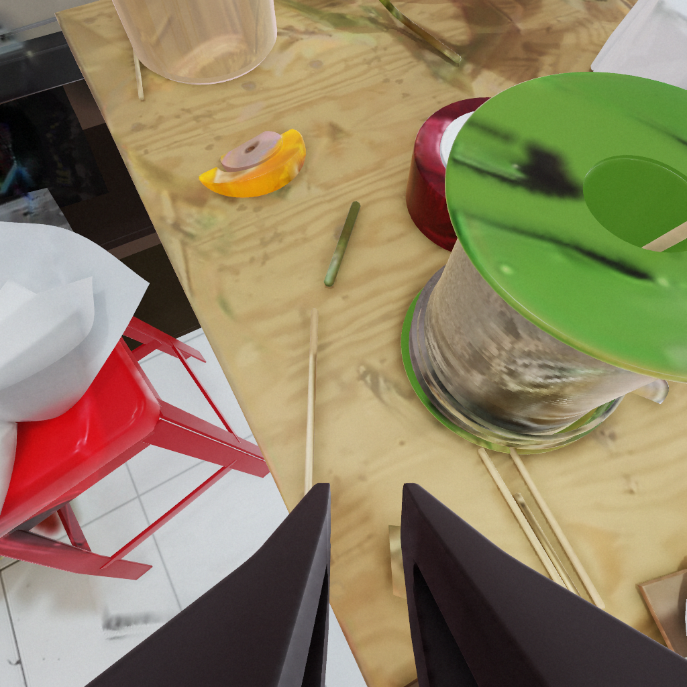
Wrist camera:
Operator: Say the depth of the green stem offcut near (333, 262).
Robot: 21.2 centimetres
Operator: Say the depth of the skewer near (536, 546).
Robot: 16.3 centimetres
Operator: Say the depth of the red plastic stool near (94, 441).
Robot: 48.4 centimetres
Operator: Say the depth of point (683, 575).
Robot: 15.8 centimetres
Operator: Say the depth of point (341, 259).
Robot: 21.5 centimetres
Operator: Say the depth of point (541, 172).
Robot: 10.9 centimetres
